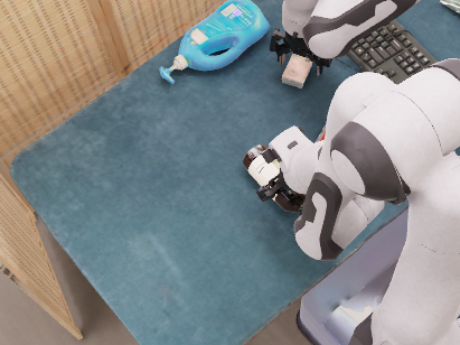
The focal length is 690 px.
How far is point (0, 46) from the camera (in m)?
1.785
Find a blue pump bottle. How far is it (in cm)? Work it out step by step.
Pixel: (231, 16)
Edge pixels: (187, 63), (259, 8)
Apparent size = sqrt((259 - 187)^2 + (63 - 8)^2) = 91 px
Physical size: about 22.6 cm
Depth = focal length * physical size / apparent size = 690 * 22.6 / 91 = 171.4 cm
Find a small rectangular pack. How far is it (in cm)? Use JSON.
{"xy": [296, 75], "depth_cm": 164.8}
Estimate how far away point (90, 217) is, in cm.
157.7
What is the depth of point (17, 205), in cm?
222.2
